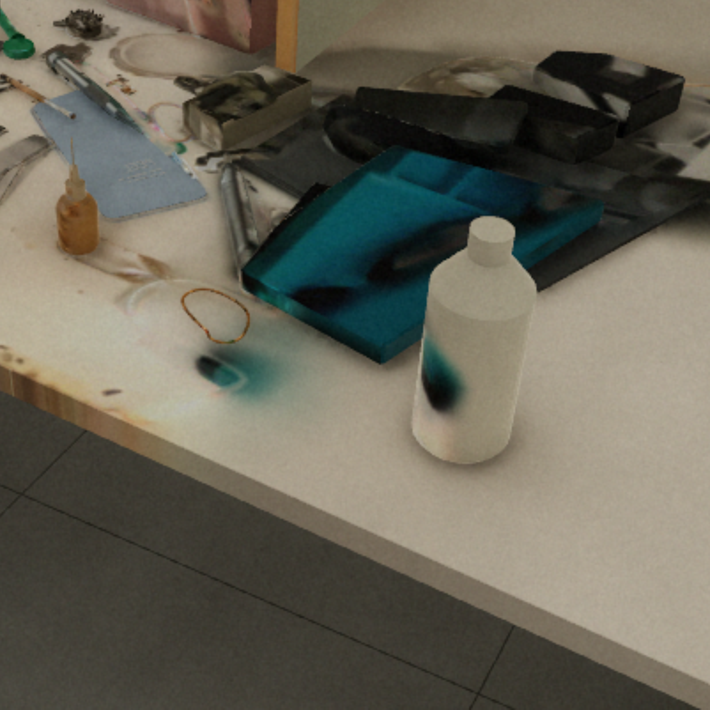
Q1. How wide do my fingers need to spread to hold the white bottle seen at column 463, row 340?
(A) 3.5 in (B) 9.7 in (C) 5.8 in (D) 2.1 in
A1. D

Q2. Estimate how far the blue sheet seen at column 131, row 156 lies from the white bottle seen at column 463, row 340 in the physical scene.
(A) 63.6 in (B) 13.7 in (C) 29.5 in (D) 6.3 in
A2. B

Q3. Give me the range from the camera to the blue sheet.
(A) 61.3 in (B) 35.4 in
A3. B

